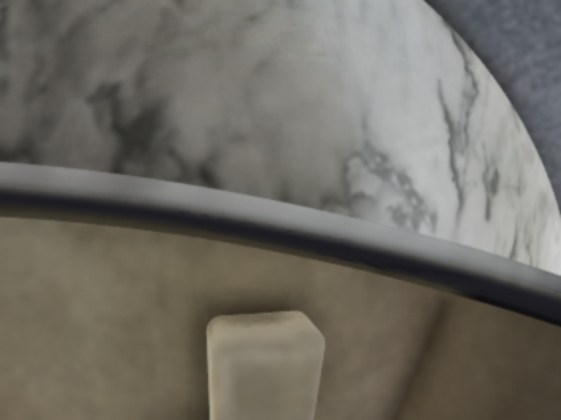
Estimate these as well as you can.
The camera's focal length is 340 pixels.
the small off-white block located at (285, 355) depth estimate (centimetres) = 6.9
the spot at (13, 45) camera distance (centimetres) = 7.1
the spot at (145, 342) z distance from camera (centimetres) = 8.0
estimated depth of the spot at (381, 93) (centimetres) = 11.9
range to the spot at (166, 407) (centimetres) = 8.4
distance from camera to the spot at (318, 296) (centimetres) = 9.2
